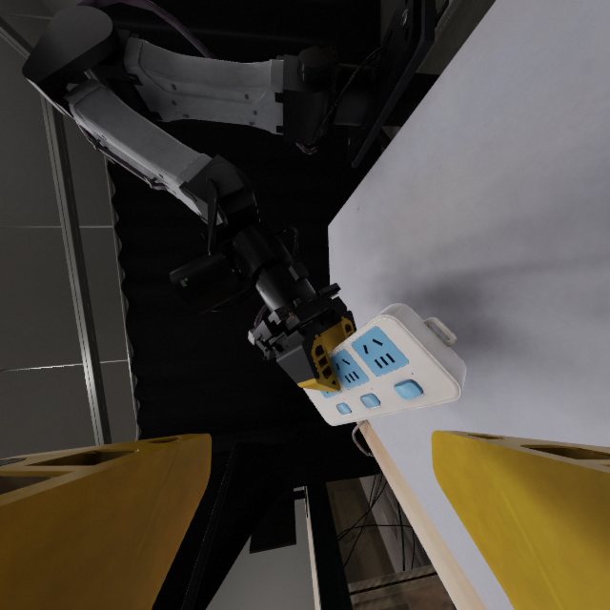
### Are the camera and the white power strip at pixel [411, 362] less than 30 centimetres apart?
yes

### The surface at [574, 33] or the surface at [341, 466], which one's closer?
surface at [574, 33]

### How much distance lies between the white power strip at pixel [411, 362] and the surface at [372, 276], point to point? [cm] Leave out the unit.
24.2

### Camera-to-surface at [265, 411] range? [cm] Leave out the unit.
143.4

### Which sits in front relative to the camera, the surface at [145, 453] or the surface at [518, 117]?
surface at [145, 453]

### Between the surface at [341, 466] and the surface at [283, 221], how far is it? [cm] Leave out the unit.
187.7

